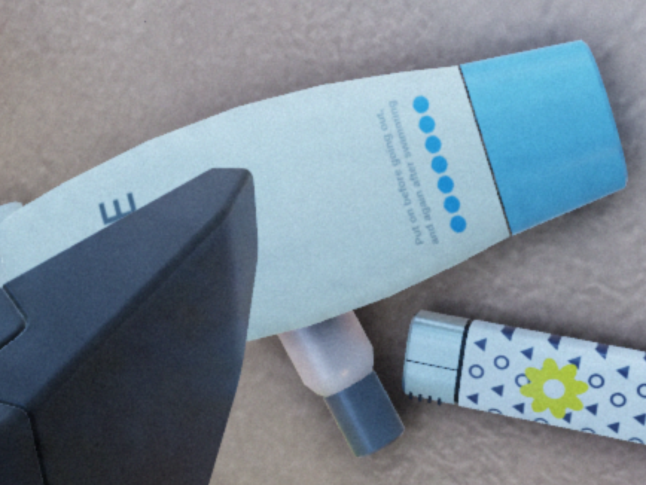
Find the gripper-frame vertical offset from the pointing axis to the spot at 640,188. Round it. 7 cm down.
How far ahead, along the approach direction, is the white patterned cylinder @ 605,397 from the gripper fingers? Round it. 11 cm.
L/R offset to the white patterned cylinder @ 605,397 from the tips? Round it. 3 cm right.
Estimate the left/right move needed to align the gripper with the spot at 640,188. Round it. 4 cm right.
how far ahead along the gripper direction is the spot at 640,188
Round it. 14 cm.
